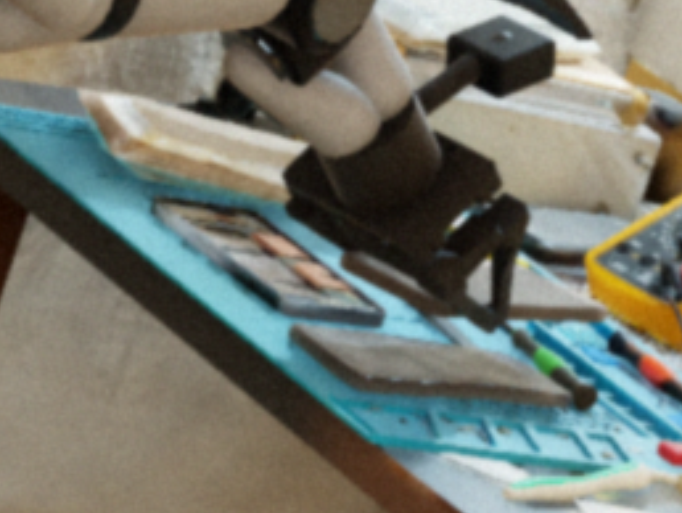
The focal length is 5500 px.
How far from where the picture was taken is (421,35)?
10.428 feet

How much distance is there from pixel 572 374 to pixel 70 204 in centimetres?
29.3

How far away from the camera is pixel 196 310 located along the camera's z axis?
2.893 m

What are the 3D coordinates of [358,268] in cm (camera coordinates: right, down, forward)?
(0.9, 0.6, 283.2)

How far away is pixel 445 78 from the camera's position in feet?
9.144

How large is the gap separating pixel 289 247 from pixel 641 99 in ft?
1.168

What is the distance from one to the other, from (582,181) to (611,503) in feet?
1.695

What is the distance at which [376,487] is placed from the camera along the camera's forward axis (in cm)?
274.6

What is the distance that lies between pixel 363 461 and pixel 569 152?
0.548m

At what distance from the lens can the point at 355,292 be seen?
2.971 m

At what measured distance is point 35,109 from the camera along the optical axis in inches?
124.13

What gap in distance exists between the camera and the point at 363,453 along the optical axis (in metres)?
2.759

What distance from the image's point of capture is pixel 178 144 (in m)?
3.071

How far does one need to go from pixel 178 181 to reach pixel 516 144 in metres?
0.259

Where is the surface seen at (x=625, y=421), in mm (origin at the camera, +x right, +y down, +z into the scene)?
(151, 88, 2932)

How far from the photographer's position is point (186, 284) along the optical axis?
2900mm

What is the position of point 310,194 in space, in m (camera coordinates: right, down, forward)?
(-0.015, -0.032, 2.793)
